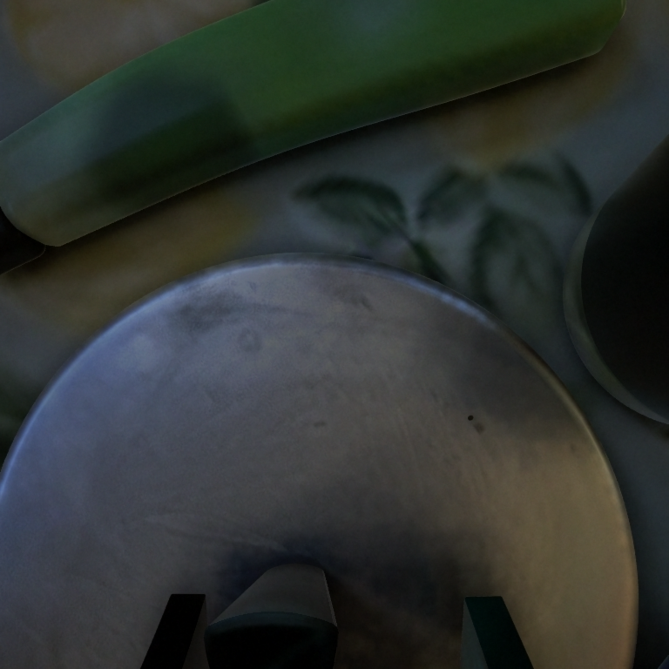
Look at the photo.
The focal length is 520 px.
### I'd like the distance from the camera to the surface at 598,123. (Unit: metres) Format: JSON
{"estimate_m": 0.150}

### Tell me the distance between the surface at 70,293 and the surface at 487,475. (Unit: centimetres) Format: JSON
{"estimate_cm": 12.5}

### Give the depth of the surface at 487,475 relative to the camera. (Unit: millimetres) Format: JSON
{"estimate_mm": 118}

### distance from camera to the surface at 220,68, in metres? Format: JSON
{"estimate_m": 0.133}

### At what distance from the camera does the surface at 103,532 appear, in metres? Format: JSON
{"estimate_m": 0.121}

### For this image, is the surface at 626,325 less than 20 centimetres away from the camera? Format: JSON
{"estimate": true}

